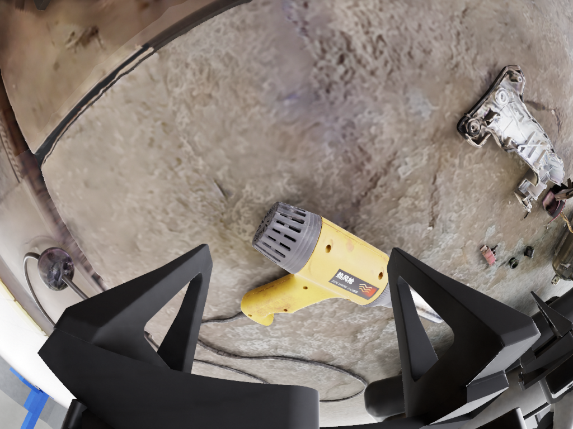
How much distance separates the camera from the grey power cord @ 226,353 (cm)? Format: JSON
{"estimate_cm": 38.2}
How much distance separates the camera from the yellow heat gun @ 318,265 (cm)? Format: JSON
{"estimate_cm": 20.0}
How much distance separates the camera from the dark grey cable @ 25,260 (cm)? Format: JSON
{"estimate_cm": 27.8}
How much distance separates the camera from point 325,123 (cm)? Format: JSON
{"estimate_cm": 20.0}
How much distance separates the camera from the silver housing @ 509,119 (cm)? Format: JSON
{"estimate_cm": 16.4}
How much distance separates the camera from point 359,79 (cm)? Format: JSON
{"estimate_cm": 17.9}
